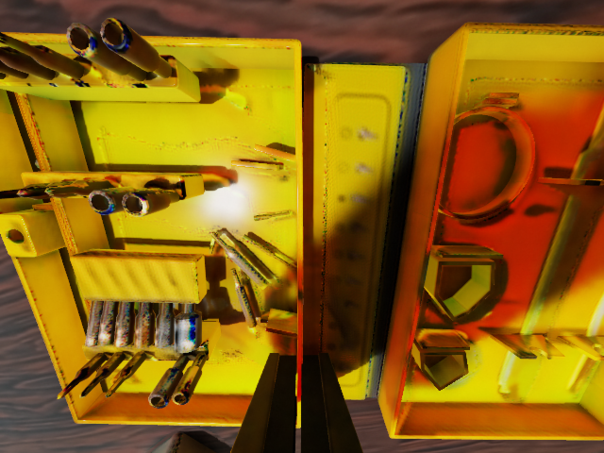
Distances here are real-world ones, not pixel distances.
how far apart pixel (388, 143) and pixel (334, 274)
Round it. About 5 centimeters.
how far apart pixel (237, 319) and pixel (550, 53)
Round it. About 14 centimeters.
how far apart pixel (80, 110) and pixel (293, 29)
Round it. About 8 centimeters.
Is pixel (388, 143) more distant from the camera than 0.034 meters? yes
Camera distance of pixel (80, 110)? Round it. Roughly 7 centimeters from the viewpoint.
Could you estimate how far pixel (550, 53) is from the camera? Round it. Close to 6 centimeters.
